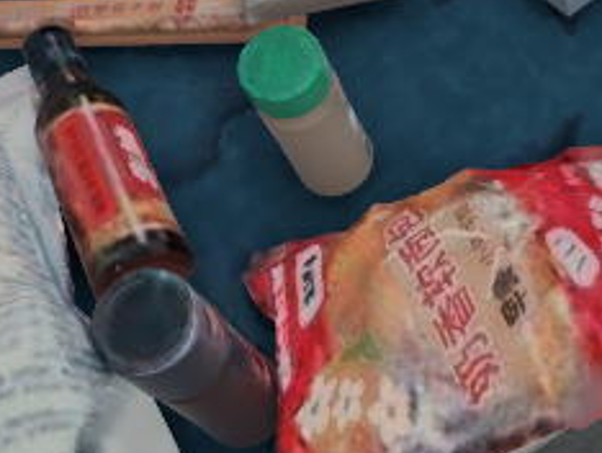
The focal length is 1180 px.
**Length of the straight line joining the dark sauce bottle near column 117, row 220 and the red food bag near column 456, row 315? Use a full sentence.**
The actual distance between the dark sauce bottle near column 117, row 220 and the red food bag near column 456, row 315 is close to 16.9 cm.

**Length of the straight line joining pixel column 333, row 441 and pixel column 176, row 389? Use a full sentence.**
The actual distance between pixel column 333, row 441 and pixel column 176, row 389 is close to 7.8 cm.

**Length of the straight line joining pixel column 178, row 407 and pixel column 99, row 271? Use a full sentence.**
The actual distance between pixel column 178, row 407 and pixel column 99, row 271 is close to 9.8 cm.

**Length of the straight line joining pixel column 574, row 178 and pixel column 353, row 27? Use a full sentence.**
The actual distance between pixel column 574, row 178 and pixel column 353, row 27 is close to 15.7 cm.

